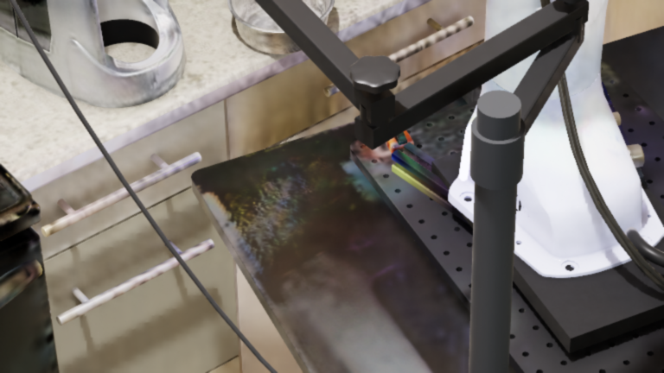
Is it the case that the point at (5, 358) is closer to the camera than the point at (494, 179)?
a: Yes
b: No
b
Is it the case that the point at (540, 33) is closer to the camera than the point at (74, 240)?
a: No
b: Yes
b
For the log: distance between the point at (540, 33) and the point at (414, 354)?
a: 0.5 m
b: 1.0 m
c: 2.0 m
a
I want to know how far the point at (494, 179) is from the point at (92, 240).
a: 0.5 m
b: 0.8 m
b
